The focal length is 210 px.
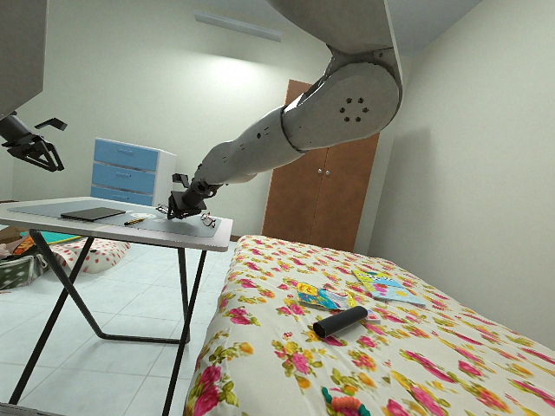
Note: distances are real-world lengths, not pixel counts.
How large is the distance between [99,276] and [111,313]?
430 mm

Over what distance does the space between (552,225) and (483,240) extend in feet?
1.12

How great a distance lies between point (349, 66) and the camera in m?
0.26

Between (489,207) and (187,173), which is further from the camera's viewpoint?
(187,173)

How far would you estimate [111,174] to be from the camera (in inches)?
77.21

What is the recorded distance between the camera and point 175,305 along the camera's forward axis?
1.18 m

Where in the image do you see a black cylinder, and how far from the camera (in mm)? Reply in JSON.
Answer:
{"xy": [323, 328], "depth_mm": 521}

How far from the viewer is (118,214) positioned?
25.04 inches

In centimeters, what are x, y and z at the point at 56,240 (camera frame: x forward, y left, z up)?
(129.3, 138.6, -20.4)

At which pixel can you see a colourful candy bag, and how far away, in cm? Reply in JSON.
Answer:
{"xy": [307, 295], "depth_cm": 68.6}

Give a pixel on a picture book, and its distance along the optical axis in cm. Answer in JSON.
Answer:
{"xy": [401, 296], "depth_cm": 90.8}

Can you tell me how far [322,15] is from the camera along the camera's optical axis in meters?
0.22

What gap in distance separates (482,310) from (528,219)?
62.6 cm

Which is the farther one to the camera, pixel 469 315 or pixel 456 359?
pixel 469 315

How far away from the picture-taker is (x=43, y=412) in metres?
0.41

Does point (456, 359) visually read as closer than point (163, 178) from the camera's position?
Yes

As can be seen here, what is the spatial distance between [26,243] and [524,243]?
2.88 m

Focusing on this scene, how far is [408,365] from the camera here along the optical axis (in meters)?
0.48

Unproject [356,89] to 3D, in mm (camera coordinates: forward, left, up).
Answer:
(267, -103, 153)

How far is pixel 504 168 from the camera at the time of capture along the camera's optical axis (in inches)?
53.02
